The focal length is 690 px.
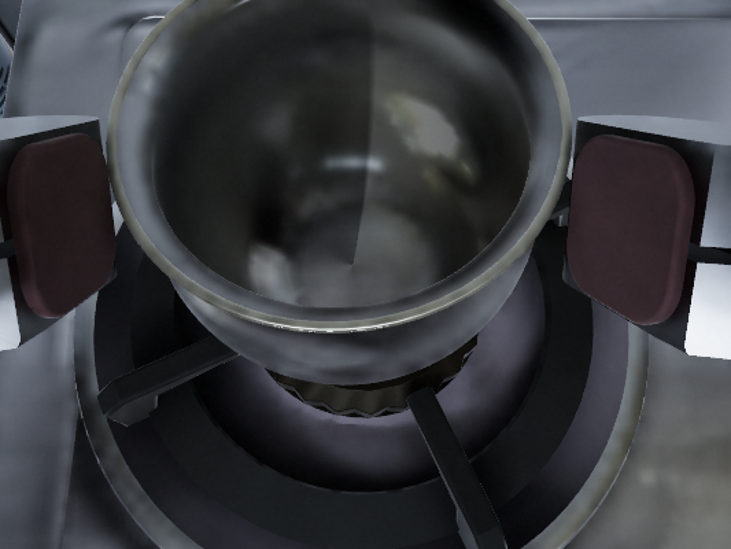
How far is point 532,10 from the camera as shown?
31.1 centimetres

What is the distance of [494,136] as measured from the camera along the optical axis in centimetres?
18.8

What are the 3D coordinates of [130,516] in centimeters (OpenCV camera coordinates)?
(-8.0, 8.2, 23.6)

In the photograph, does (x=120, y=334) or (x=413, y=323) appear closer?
(x=413, y=323)

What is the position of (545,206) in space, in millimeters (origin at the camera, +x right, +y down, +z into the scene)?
(34, -13, 133)

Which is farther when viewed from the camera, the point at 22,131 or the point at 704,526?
the point at 704,526

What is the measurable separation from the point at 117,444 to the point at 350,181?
122 mm

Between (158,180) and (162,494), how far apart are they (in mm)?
119

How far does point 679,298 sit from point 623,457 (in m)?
0.151

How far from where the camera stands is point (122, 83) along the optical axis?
147 mm

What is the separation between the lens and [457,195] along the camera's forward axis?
20.7 cm

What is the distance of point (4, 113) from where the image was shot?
28.8cm

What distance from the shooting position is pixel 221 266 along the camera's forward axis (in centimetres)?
19.7

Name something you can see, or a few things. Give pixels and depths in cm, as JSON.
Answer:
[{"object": "small steel pot", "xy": [435, 144], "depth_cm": 20.7}, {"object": "stove burner", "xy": [429, 508], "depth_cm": 22.6}]

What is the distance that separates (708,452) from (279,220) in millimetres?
172

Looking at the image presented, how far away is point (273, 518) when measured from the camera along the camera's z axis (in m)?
0.226

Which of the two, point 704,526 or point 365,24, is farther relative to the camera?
point 704,526

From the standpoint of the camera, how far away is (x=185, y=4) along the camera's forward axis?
0.513 ft
